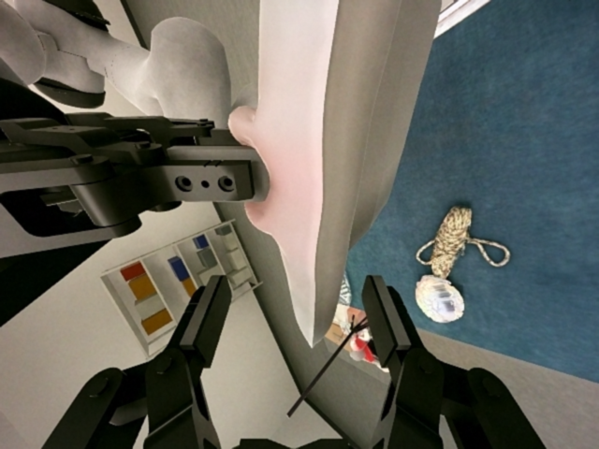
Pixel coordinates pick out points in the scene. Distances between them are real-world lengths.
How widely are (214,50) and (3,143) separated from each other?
0.291m

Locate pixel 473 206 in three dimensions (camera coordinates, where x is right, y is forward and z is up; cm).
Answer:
(35.6, 42.0, 3.7)

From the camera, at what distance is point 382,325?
91mm

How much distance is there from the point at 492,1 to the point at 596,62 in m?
0.162

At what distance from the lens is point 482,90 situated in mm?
348

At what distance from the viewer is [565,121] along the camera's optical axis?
0.301 metres

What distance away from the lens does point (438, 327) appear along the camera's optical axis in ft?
1.935

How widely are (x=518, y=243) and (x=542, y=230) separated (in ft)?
0.136

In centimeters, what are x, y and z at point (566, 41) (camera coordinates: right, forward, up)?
(36.0, 27.6, 24.6)

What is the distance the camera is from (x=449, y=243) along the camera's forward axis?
440mm

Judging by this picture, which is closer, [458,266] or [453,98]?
[453,98]

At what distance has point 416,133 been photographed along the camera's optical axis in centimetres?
44.1

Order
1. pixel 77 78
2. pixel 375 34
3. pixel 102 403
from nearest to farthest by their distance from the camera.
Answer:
pixel 375 34 < pixel 102 403 < pixel 77 78

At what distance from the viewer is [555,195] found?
335mm

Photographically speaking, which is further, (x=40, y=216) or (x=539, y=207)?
(x=539, y=207)

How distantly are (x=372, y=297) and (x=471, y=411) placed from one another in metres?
0.047

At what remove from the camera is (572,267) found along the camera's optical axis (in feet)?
1.159
